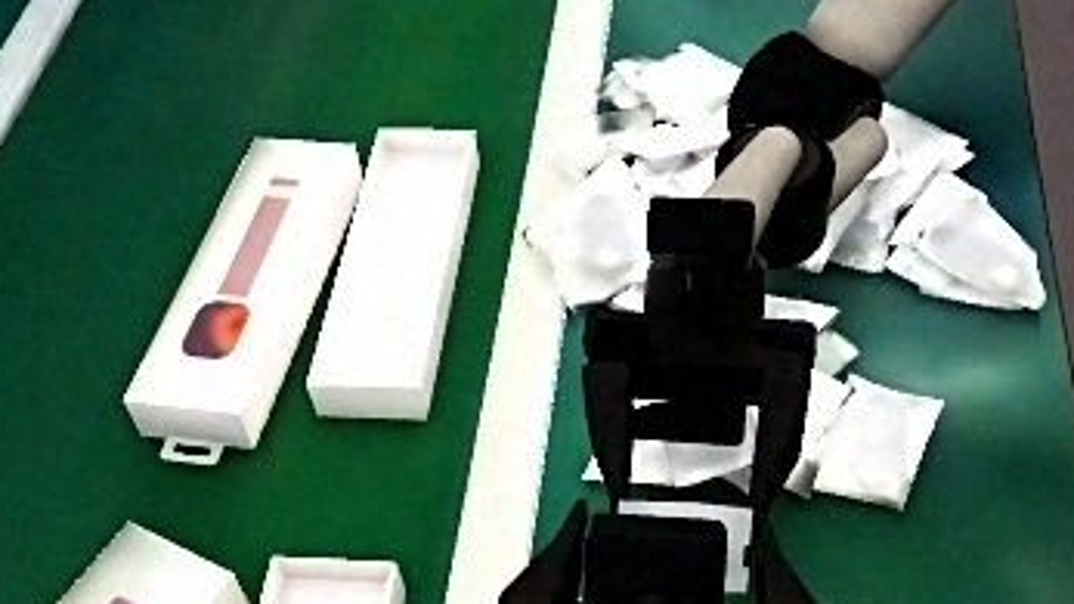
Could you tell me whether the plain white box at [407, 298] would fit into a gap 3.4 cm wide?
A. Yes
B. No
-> B
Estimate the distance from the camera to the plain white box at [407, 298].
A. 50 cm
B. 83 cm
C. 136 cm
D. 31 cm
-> B
